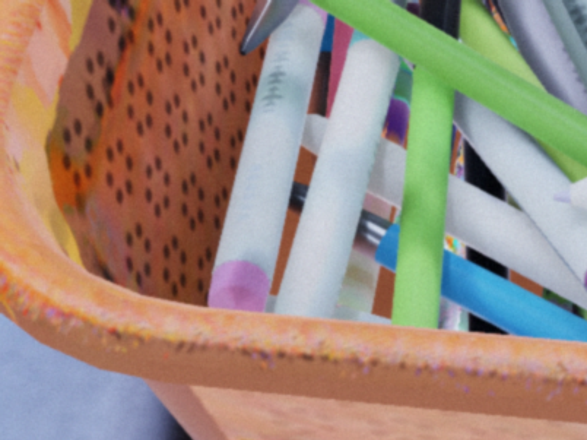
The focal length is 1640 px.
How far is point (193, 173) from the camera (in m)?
0.315
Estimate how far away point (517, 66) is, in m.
0.338
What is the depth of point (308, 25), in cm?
34.7
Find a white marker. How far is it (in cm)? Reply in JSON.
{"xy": [326, 227], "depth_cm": 29.8}
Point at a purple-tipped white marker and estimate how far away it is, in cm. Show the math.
Location: (240, 290)
Edges: (242, 150), (296, 161)
Span in pixels = sqrt((296 - 242)^2 + (161 - 150)^2) = 55 px
Actual span ≈ 1.0 cm
Distance from the camera = focal length * actual span / span in pixels = 1640 * 1.0 / 55 = 29.8 cm
